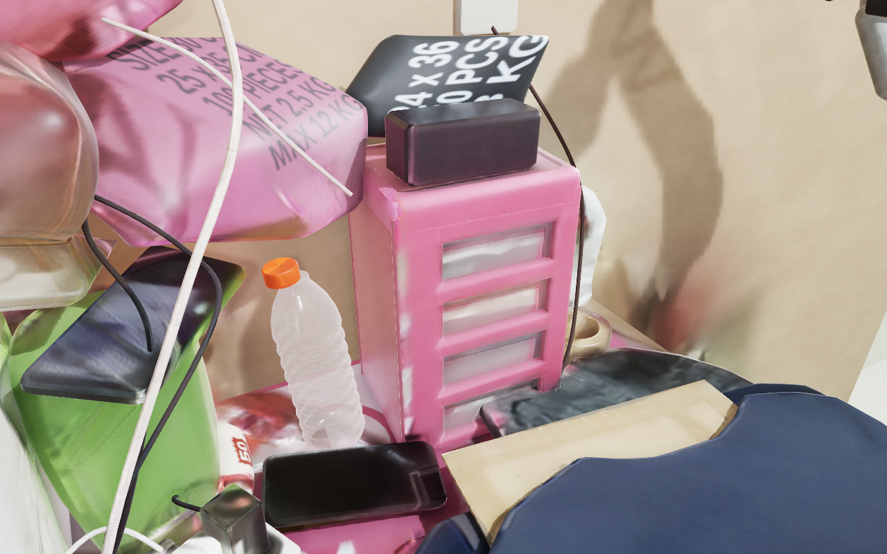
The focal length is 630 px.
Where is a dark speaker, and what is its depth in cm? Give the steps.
Pixel: (512, 138)
Endpoints: (386, 150), (539, 133)
Apparent size = √((539 − 386)² + (150 − 133)²) = 154 px
True size ≈ 13.1 cm
Depth = focal length × true size ÷ apparent size = 630 × 13.1 ÷ 154 = 53.6 cm
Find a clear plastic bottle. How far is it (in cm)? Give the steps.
Pixel: (310, 338)
Endpoints: (283, 368), (348, 353)
Apparent size = √((348 − 283)² + (368 − 353)²) = 67 px
True size ≈ 6.0 cm
Depth = focal length × true size ÷ apparent size = 630 × 6.0 ÷ 67 = 56.4 cm
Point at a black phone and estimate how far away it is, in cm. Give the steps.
Pixel: (389, 466)
Endpoints: (261, 492), (440, 471)
Apparent size = √((440 − 261)² + (492 − 471)²) = 180 px
True size ≈ 15.9 cm
Depth = focal length × true size ÷ apparent size = 630 × 15.9 ÷ 180 = 55.6 cm
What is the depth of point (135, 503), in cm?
47.3
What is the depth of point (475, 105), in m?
0.54
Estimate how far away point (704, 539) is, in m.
0.46
